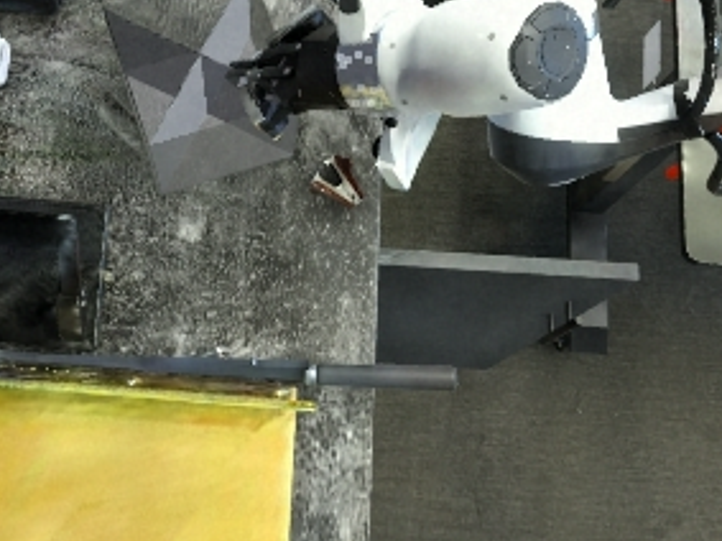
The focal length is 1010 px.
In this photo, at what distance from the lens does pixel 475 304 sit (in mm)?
1298

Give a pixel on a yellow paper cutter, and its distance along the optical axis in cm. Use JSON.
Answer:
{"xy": [39, 529], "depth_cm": 92.2}

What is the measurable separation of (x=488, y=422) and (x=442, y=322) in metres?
0.555

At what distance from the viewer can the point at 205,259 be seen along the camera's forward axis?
1050 millimetres

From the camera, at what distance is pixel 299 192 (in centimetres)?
107.8

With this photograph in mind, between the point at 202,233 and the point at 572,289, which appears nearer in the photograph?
the point at 202,233

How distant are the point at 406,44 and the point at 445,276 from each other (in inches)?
17.71

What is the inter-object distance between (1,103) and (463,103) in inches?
22.60

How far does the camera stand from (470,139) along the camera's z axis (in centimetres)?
204.8

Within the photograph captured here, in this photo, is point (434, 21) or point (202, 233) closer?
point (434, 21)

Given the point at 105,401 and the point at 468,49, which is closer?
the point at 468,49

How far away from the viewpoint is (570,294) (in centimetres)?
122.1

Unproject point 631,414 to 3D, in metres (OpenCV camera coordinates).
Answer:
(0.503, 0.267, 1.960)

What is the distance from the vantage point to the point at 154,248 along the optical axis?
3.431 feet

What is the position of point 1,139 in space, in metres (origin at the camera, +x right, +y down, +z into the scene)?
(-0.386, -0.141, 1.053)

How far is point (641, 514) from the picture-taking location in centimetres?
192.0

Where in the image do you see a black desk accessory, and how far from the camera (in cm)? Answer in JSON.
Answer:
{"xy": [8, 287], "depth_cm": 100.1}

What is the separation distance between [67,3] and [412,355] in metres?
0.869

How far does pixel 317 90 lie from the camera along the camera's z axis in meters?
0.828
